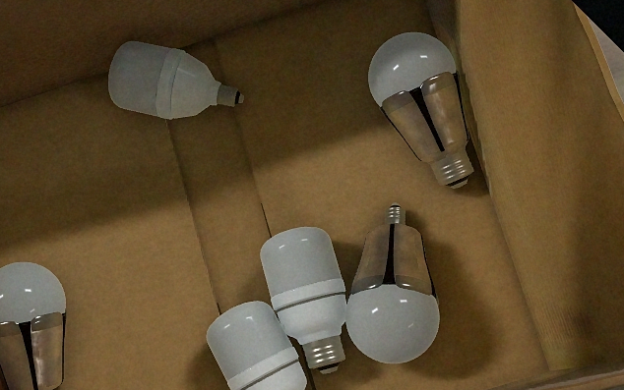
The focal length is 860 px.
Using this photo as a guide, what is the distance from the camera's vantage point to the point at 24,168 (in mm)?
638

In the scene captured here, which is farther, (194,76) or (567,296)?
(194,76)

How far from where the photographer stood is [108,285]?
0.61 meters

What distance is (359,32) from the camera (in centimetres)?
64.8

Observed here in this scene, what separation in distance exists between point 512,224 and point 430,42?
0.433ft

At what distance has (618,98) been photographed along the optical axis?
37.7 cm

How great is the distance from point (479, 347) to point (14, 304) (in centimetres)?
31.2

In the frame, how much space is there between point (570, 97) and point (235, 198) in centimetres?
27.6

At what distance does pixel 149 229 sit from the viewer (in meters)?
0.62

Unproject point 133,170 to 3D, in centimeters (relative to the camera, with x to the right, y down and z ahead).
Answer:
(-13.2, -1.8, 63.2)

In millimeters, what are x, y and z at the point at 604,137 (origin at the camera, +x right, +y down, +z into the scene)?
(129, -25, 394)

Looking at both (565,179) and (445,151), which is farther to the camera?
(445,151)

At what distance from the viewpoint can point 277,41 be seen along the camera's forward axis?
0.65 meters

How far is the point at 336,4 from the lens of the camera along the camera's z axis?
2.147 feet

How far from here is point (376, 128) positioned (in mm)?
629

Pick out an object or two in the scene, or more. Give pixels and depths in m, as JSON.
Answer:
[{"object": "globe bulb", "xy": [9, 317], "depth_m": 0.555}]
